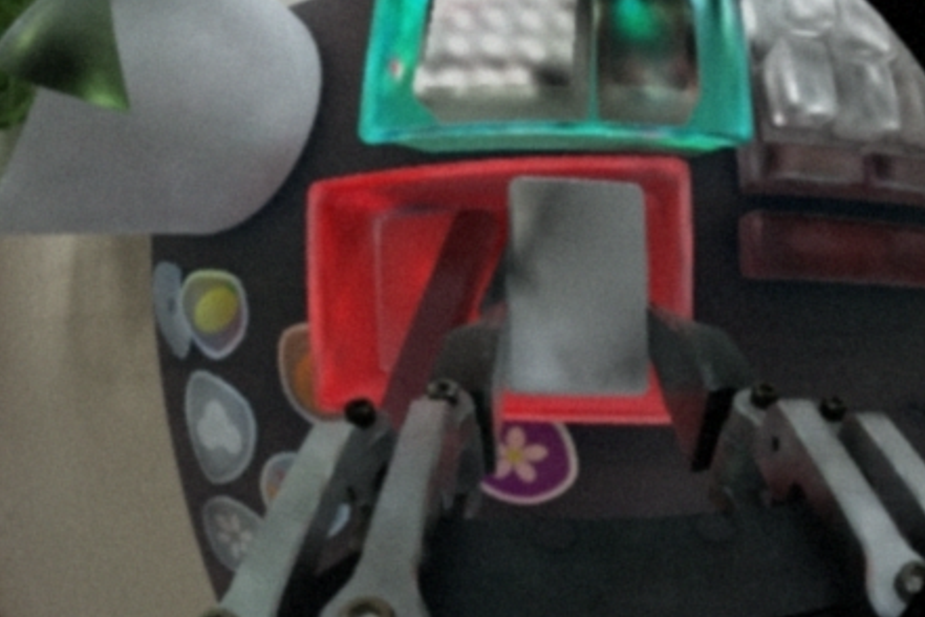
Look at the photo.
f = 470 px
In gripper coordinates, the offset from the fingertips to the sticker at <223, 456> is 20.9 centimeters left, 12.5 centimeters down and 6.2 centimeters forward.
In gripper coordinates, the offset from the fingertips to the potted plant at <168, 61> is 13.9 centimeters left, 9.3 centimeters up and 1.1 centimeters forward.
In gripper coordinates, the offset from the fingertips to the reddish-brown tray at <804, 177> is 9.3 centimeters right, 4.4 centimeters up and 4.0 centimeters forward.
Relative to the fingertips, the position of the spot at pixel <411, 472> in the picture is lower.
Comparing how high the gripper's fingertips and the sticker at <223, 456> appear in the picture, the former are higher.
